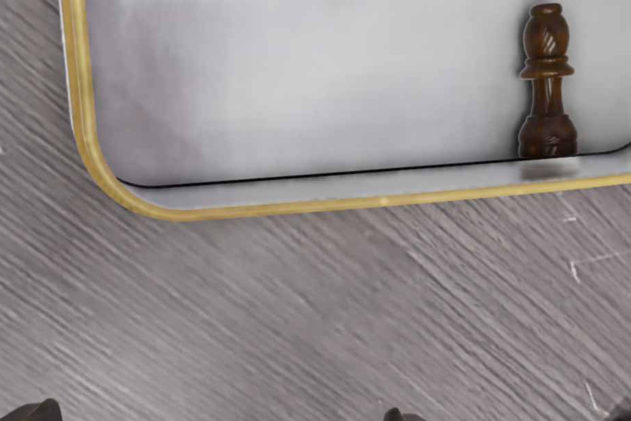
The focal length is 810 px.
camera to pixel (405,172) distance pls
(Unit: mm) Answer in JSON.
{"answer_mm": 232}

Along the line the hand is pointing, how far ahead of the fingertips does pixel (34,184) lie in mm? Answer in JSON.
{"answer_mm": 86}

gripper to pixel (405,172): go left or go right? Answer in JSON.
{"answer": "right"}

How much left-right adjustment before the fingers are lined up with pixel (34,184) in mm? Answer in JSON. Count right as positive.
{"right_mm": -53}

